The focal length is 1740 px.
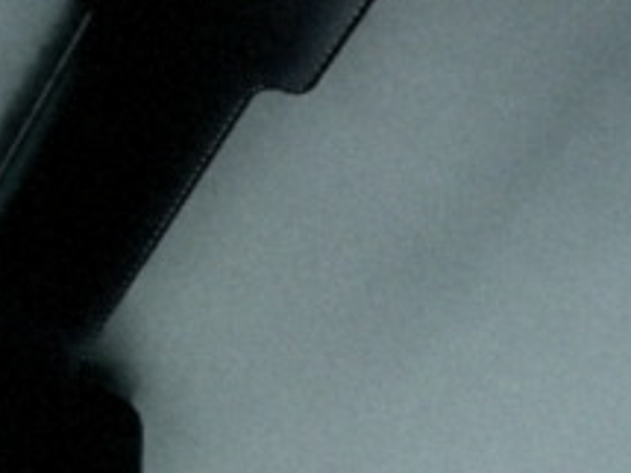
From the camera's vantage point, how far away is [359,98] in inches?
7.68

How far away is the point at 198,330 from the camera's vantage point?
219 mm

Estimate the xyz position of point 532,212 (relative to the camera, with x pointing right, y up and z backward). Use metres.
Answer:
(0.025, 0.003, -0.206)

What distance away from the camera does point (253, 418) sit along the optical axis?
0.230m

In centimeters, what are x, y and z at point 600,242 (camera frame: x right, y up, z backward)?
(3.3, -0.1, -20.9)

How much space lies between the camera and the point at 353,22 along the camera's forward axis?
18.0 centimetres

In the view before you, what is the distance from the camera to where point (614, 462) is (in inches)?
9.27

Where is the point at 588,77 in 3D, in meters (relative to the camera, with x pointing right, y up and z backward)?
(0.029, 0.017, -0.193)

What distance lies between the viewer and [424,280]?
0.213 metres

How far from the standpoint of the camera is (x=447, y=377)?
225 millimetres

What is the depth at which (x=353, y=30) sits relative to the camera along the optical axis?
18.1 cm

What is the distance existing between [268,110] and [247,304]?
0.030 m

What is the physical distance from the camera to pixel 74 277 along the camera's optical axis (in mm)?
202
